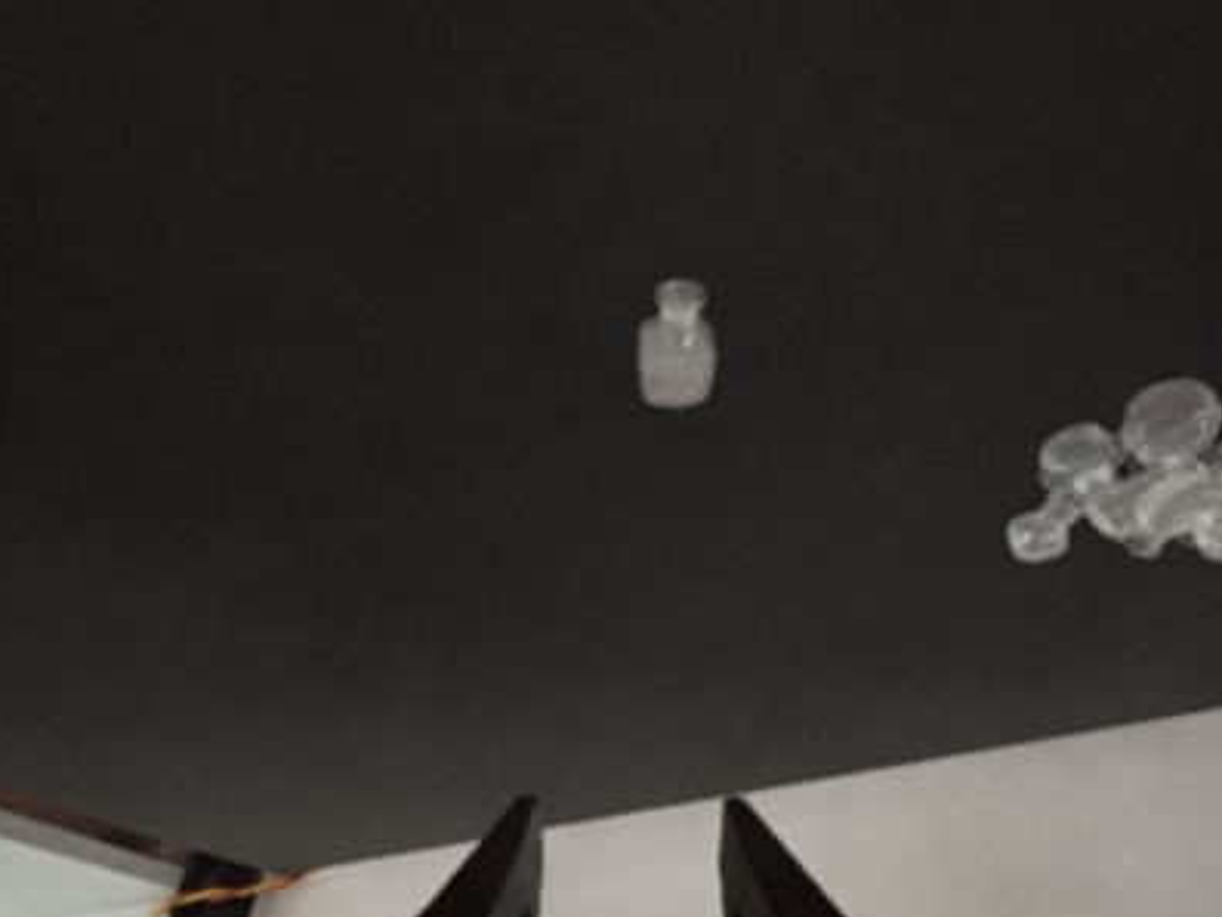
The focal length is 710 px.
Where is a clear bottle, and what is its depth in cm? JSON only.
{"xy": [689, 353], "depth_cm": 14.5}
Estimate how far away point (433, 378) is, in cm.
16.5
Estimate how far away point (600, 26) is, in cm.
11.4
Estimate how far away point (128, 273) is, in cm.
14.4
